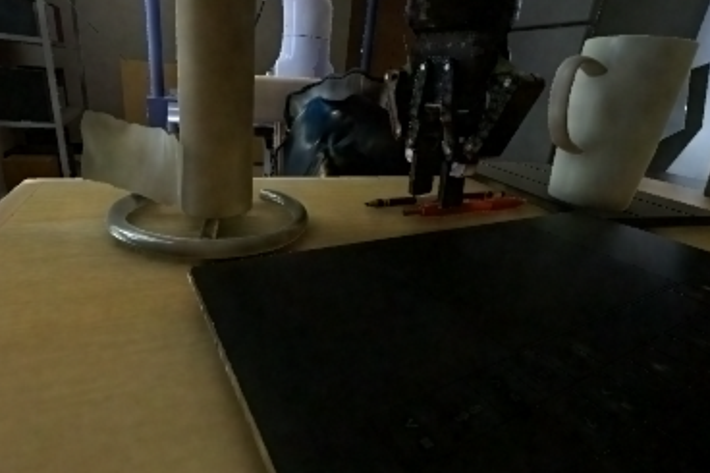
**Question:** How wide do my fingers need to spread to hold the white mug at (604, 126)?
a. 179 millimeters
b. 285 millimeters
c. 112 millimeters
d. 453 millimeters
**Answer:** c

**Question:** Determine the distance from the white mug at (604, 126) to the paper towel holder at (118, 209).
a. 193 millimeters
b. 405 millimeters
c. 847 millimeters
d. 92 millimeters
**Answer:** b

**Question:** How far is the paper towel holder at (118, 209) from me, looking through this camera?
a. 142 millimeters
b. 249 millimeters
**Answer:** b

